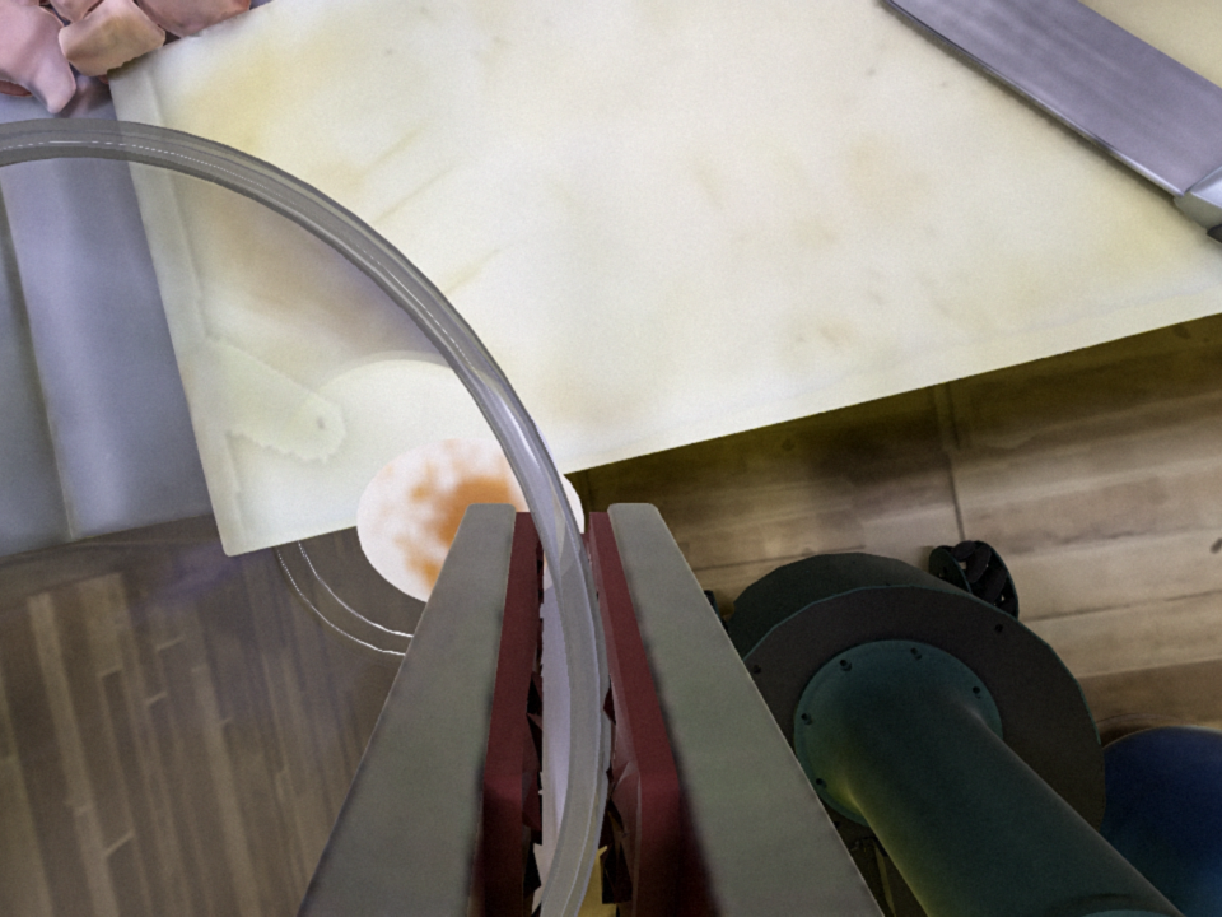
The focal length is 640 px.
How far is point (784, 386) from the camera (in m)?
0.286
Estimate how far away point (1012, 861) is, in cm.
48.6
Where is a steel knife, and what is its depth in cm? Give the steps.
Location: (1141, 93)
Endpoints: (1126, 164), (1192, 71)
Span in pixels = √((1192 - 1126)² + (164 - 71)²) = 114 px
Actual span ≈ 4.3 cm
Distance = focal length · actual span / span in pixels = 640 · 4.3 / 114 = 24.1 cm
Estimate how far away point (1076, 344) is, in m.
0.270
